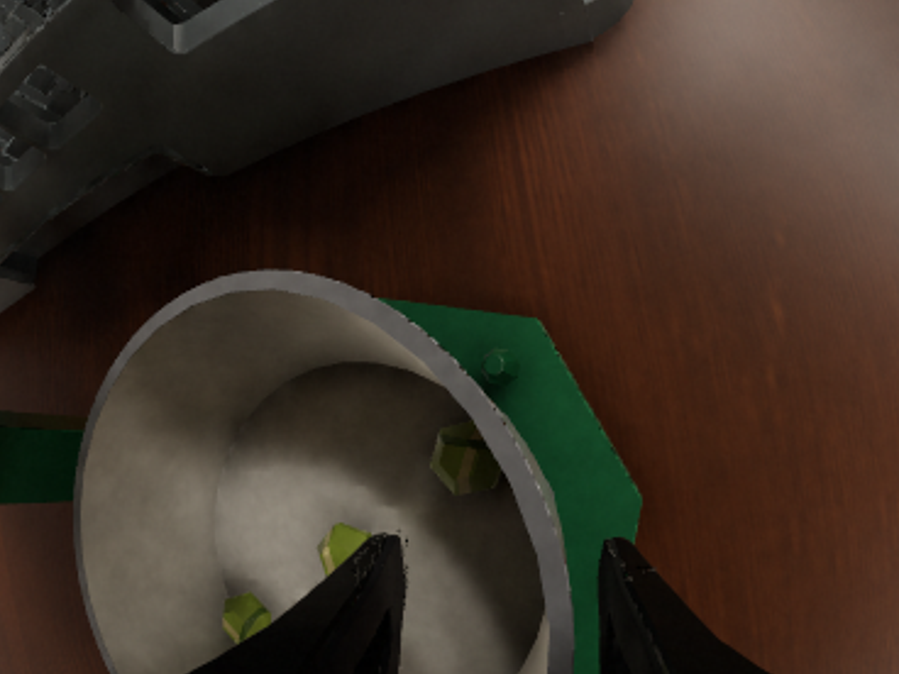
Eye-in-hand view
Ignoring sideways offset, the spot at pixel [59, 540] is ahead of the fingertips along the approach axis by 3 inches.
Ignoring sideways offset, the spot at pixel [54, 162] is ahead of the fingertips along the approach axis by 4 inches.
Taken left-right from the claw, the spot at pixel [54, 162] is located 7 inches left.
In the gripper's frame, the spot at pixel [59, 540]'s up/down displacement from the approach line is 4 inches down.
